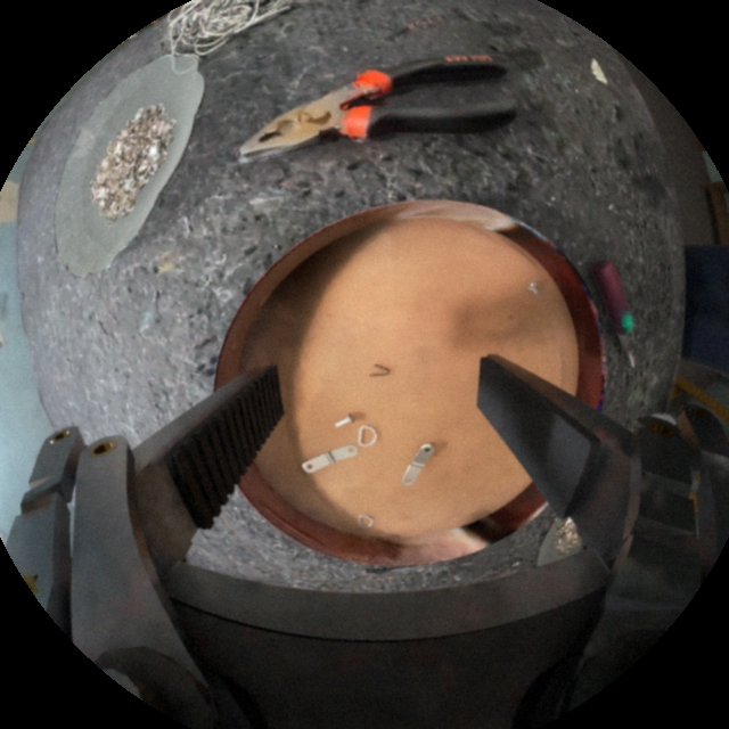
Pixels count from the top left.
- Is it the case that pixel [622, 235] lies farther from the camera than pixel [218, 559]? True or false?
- False
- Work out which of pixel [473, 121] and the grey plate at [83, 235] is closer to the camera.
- Pixel [473, 121]
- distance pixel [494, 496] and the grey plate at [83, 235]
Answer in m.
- Around 0.387 metres
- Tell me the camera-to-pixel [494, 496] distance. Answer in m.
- Around 0.172 metres
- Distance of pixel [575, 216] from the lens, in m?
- Around 0.125 metres
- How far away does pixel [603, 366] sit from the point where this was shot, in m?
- Around 0.120 metres
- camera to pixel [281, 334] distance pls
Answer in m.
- Around 0.147 metres
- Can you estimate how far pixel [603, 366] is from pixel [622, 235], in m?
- Around 0.108 metres
